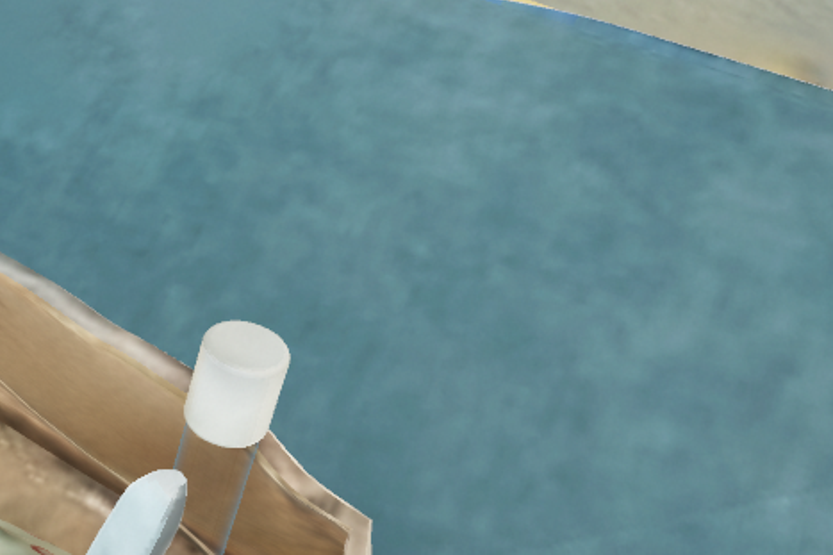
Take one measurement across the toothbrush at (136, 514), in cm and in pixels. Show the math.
Real size ≈ 1.5 cm
Opposite edges: (115, 503), (174, 536)
Size in pixels = √((174 - 115)² + (536 - 503)²) = 68 px
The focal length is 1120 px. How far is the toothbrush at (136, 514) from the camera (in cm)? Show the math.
Distance = focal length · real size / size in pixels = 1120 · 1.5 / 68 = 24.7 cm
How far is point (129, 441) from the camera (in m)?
0.303
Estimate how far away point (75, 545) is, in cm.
38.8
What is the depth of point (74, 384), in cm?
29.6
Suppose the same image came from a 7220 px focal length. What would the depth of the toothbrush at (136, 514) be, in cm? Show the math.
Distance = focal length · real size / size in pixels = 7220 · 1.5 / 68 = 159.3 cm
